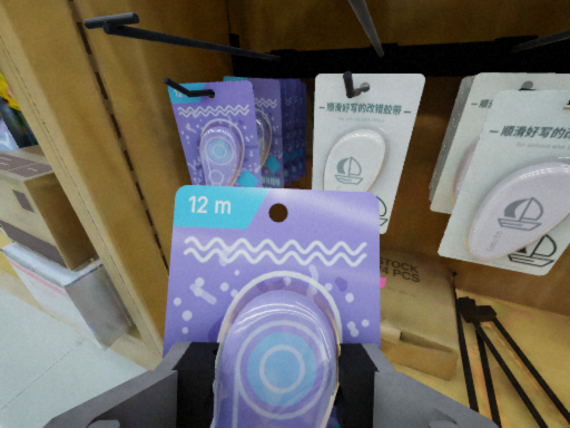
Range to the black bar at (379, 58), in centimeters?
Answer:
27.8 cm.
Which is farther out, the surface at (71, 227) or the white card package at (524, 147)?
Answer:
The surface at (71, 227).
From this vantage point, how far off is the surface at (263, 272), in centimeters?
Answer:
8.8 cm.
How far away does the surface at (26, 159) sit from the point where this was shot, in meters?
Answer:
0.315 m.
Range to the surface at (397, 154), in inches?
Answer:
7.5 in.
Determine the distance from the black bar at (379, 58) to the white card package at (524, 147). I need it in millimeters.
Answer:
188 mm.
